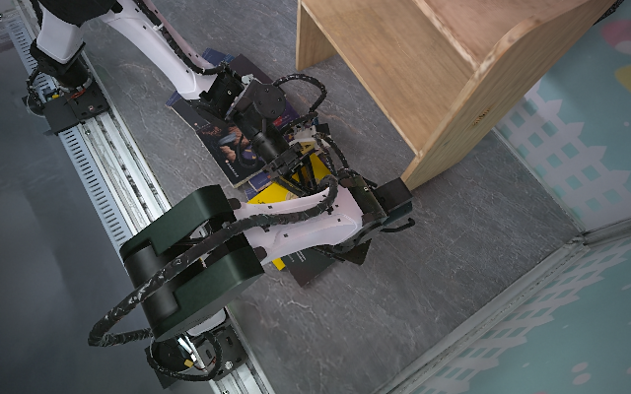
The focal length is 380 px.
At what distance from the camera does the point at (265, 274) appear?
29.6 inches

Report the depth value at the point at (288, 323).
28.5 inches

depth of the point at (357, 69)
26.7 inches

